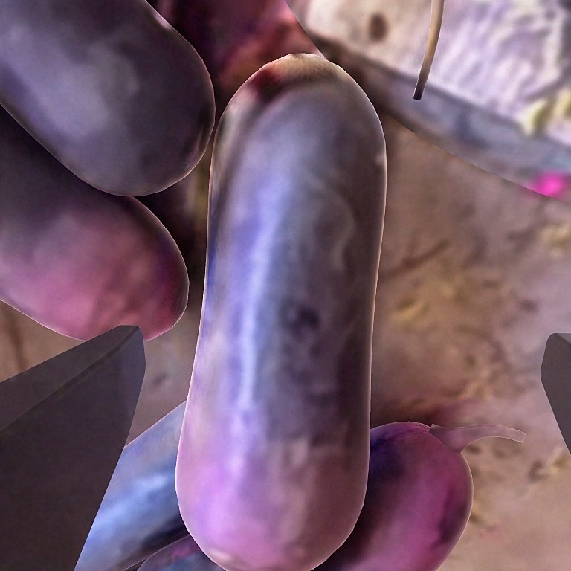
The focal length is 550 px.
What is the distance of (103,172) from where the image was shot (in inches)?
6.99

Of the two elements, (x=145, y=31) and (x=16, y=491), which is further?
(x=145, y=31)

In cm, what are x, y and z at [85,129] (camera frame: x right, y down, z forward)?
(-6.1, -4.8, 16.9)

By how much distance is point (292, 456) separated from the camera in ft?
0.57

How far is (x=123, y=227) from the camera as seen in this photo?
0.655ft

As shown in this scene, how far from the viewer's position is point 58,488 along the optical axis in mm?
78

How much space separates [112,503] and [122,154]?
0.504 feet

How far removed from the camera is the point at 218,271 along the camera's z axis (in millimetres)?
182

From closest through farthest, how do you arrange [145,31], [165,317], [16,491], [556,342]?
[16,491] < [556,342] < [145,31] < [165,317]

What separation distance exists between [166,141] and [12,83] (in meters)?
0.05

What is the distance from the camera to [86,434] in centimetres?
8.5

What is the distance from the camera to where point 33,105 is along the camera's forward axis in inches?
6.71

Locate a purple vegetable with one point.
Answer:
[280, 447]

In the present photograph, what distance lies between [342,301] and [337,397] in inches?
1.22

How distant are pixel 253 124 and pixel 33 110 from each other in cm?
6.8

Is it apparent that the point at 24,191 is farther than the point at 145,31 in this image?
Yes

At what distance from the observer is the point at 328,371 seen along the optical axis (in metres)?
0.18

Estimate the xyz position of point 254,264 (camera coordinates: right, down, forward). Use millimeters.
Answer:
(-10, -7, 175)
